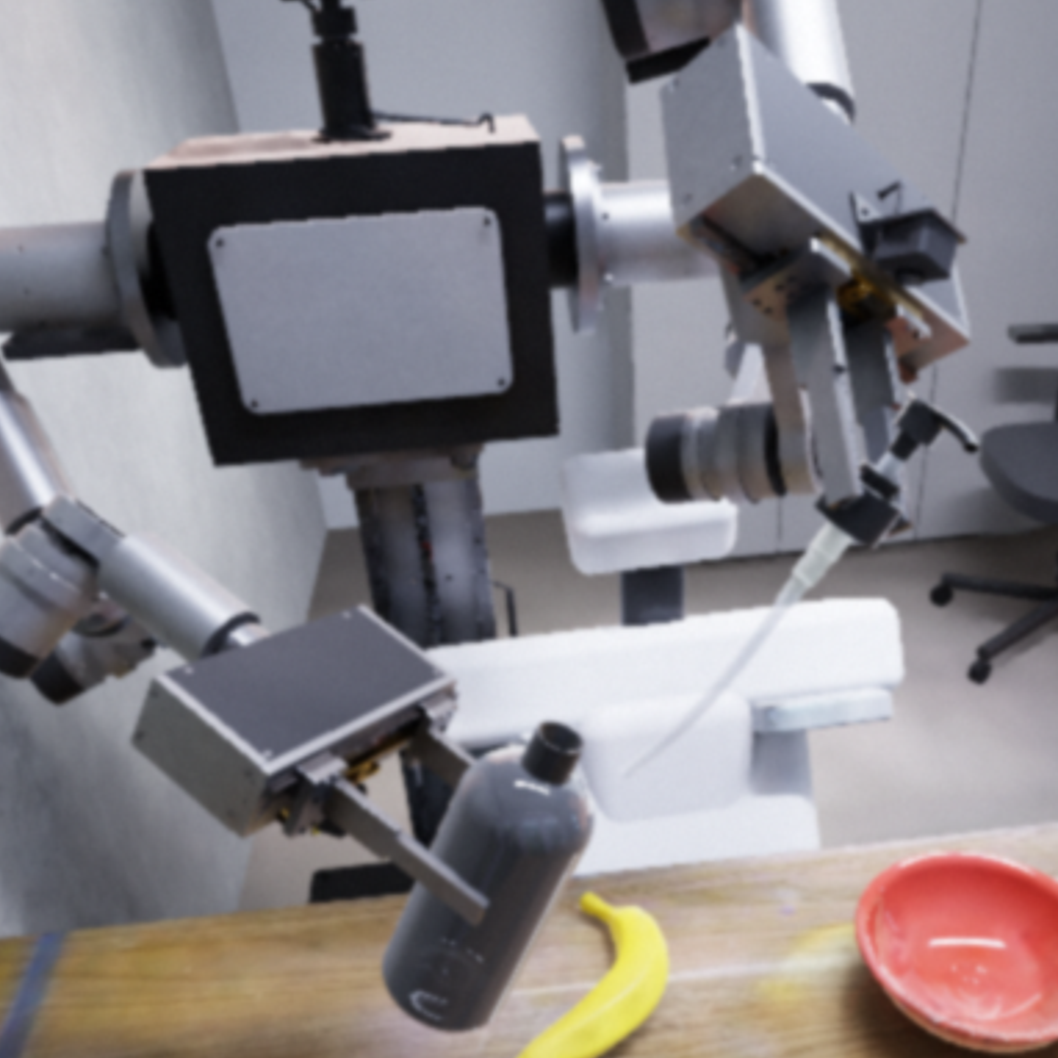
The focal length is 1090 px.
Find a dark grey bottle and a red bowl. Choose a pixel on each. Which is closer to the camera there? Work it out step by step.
Dark grey bottle: pixel (502, 812), depth ≈ 50.3 cm
Red bowl: pixel (948, 945), depth ≈ 77.3 cm
Comparison: 50.3 < 77.3
Answer: dark grey bottle
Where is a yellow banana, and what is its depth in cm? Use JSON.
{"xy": [646, 984], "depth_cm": 72.6}
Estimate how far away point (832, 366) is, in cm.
42.9
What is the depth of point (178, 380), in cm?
207.8
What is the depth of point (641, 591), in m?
1.152
